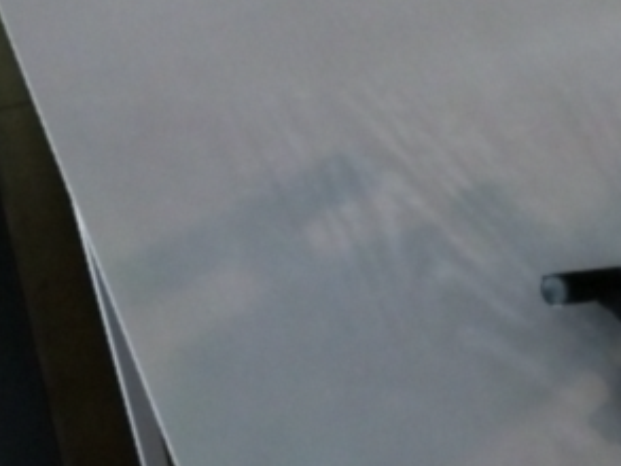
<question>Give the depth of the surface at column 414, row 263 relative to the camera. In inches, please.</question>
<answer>21.2 inches</answer>
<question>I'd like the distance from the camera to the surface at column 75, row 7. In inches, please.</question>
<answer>26.6 inches</answer>
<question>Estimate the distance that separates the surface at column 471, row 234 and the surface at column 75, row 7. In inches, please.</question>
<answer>10.7 inches</answer>
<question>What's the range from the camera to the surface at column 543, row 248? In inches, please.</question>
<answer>21.3 inches</answer>
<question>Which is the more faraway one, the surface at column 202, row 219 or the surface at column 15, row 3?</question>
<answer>the surface at column 15, row 3</answer>
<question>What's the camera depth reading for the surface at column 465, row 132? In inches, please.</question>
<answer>23.4 inches</answer>
